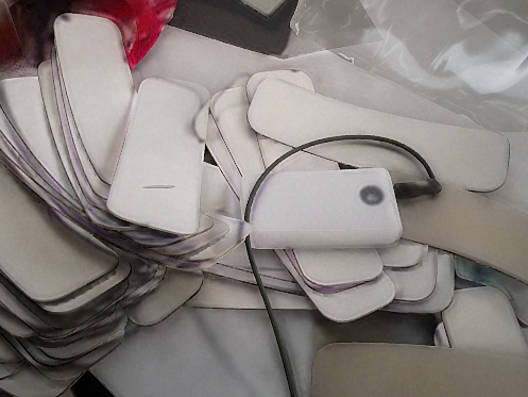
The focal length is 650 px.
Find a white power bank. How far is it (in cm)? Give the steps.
Location: (346, 204)
Edges: (344, 170), (346, 247)
Size in the image = √((346 − 344)² + (247 − 170)²) = 77 px
True size ≈ 7.0 cm
Depth = focal length × true size / size in the image = 650 × 7.0 / 77 = 59.1 cm
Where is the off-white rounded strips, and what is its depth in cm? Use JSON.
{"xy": [56, 271], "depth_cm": 46.0}
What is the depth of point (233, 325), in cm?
54.7
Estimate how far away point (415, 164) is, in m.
0.625
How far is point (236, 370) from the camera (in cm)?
52.4
